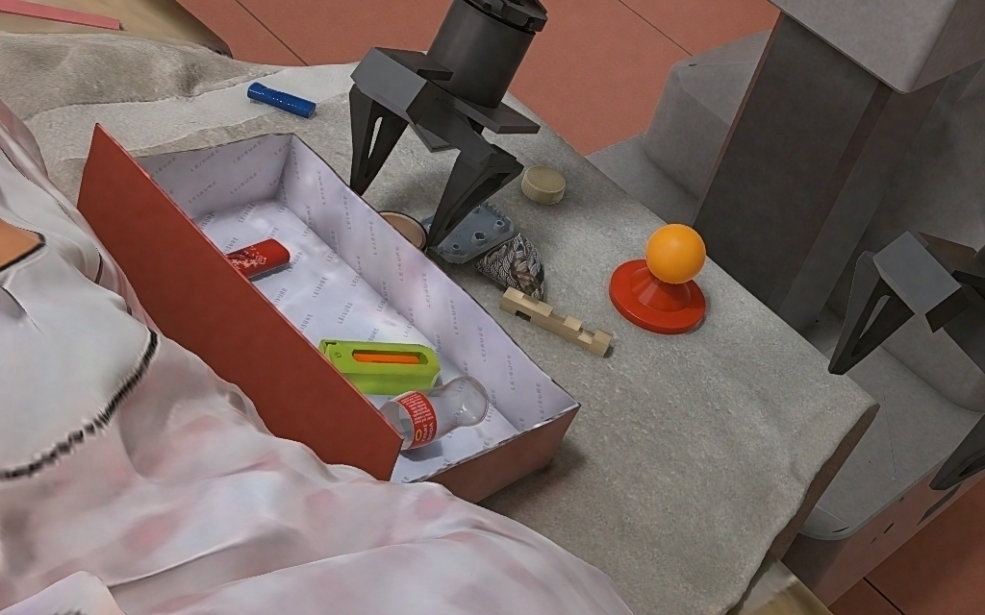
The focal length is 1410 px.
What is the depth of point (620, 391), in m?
0.925
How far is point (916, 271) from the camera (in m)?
0.696
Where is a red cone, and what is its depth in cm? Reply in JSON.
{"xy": [654, 302], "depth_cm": 97.6}
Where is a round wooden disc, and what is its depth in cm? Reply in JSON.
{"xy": [547, 182], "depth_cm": 104.9}
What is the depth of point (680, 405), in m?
0.928
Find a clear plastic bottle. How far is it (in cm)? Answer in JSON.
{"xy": [414, 420], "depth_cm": 80.4}
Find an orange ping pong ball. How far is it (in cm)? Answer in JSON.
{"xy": [675, 264], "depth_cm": 95.1}
